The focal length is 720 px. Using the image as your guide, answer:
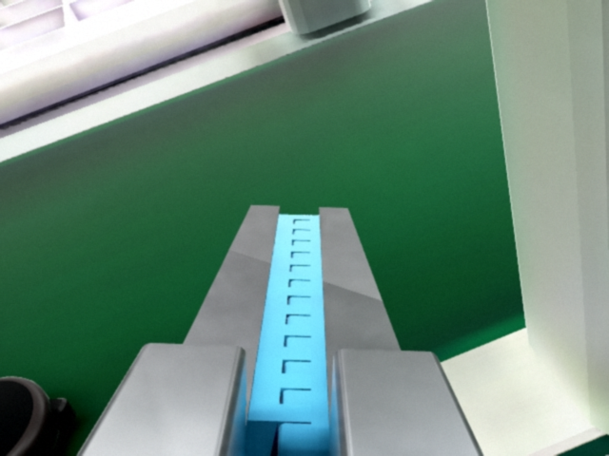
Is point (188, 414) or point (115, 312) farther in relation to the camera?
point (115, 312)

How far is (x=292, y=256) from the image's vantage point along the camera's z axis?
73mm

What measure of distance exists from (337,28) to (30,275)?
0.225 metres

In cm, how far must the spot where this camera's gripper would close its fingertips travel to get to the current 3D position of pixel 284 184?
21.6

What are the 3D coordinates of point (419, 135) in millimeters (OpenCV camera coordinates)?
(49, -40, 307)

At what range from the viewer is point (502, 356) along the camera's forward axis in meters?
0.194

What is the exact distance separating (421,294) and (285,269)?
0.168m

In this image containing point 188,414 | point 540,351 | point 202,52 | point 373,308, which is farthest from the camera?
point 202,52

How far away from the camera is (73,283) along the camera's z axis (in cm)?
28.9

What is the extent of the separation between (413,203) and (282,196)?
0.190 ft

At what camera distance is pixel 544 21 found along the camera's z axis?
0.120 m

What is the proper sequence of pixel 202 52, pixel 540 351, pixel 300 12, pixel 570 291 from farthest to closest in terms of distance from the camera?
pixel 202 52
pixel 300 12
pixel 540 351
pixel 570 291

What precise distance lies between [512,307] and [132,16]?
29.6 cm

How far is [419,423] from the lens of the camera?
0.109ft

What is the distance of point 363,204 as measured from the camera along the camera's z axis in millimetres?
278

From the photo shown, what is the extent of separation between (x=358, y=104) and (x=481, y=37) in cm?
7.8

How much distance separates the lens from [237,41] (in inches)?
17.13

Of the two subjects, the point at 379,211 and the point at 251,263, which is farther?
the point at 379,211

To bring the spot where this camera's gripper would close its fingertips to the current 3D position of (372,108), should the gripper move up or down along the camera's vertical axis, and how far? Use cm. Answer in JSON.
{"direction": "up", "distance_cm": 6.2}

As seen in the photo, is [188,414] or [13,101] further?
[13,101]

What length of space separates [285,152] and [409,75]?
3.05 inches

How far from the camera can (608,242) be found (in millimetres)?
133

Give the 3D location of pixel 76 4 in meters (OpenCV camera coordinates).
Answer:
(-0.153, -0.150, 0.482)

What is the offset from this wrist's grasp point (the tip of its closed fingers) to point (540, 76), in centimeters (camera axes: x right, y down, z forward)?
(4.3, -3.3, 3.8)

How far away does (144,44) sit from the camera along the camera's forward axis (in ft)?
1.387

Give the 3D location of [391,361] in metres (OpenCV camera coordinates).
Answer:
(0.005, 0.007, 0.039)

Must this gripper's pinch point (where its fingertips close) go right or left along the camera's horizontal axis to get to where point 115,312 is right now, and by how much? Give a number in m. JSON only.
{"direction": "left", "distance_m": 0.069}
